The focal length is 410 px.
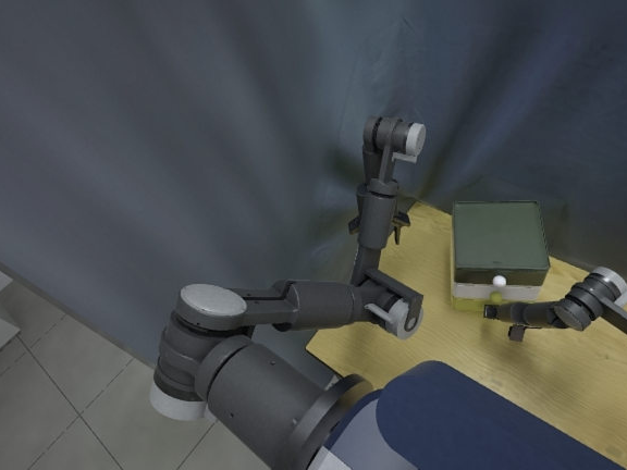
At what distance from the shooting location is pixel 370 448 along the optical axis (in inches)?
13.89

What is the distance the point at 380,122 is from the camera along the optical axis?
73.6 centimetres

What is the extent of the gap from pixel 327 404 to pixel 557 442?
246 millimetres

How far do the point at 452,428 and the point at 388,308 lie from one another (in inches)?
22.15

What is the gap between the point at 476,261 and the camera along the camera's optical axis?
93.8 centimetres

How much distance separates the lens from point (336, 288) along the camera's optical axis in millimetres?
688

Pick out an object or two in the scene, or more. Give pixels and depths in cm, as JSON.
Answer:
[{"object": "drawer cabinet", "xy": [484, 255], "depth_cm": 94.3}]

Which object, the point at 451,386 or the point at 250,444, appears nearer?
the point at 451,386

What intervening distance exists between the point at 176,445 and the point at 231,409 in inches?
63.10

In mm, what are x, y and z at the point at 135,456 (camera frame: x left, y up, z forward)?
(773, -965, 1832)

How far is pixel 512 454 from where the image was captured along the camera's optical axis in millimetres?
185

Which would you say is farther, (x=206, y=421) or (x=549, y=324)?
(x=206, y=421)

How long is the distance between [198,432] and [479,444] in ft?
6.213

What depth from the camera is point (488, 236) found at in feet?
3.183

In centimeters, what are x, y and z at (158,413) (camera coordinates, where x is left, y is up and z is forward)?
(70.9, -82.2, 192.4)

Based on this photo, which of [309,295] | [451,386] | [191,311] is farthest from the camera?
[309,295]

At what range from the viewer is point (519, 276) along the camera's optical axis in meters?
0.919

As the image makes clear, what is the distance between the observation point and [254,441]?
0.452 meters
